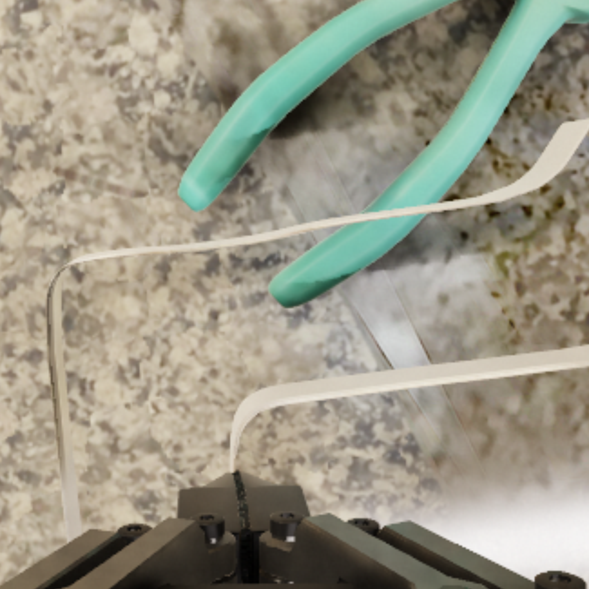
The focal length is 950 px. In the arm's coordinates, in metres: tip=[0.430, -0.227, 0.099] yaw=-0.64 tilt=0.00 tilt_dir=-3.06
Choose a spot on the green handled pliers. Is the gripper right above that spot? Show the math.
Green handled pliers: at (310, 60)
Where the gripper would land: (229, 424)
Gap right in the picture ≈ 0.024 m
Gap up in the picture ≈ 0.107 m
Picture right, in the arm's axes = (cos(yaw), sin(yaw)) = (cos(-0.64), sin(-0.64)) = (0.802, -0.597)
Picture up, in the arm's axes = (-sin(yaw), cos(yaw)) = (0.597, 0.802)
Move = gap right * picture right + gap up * picture up = 0.024 * (0.802, -0.597) + 0.107 * (0.597, 0.802) = (0.083, 0.071) m
New position = tip + move = (0.430, -0.227) + (0.083, 0.071) = (0.513, -0.156) m
Distance to move = sqrt(0.083^2 + 0.071^2) = 0.109 m
Lined up (within 0.02 m)? 0.109 >= 0.02, so no
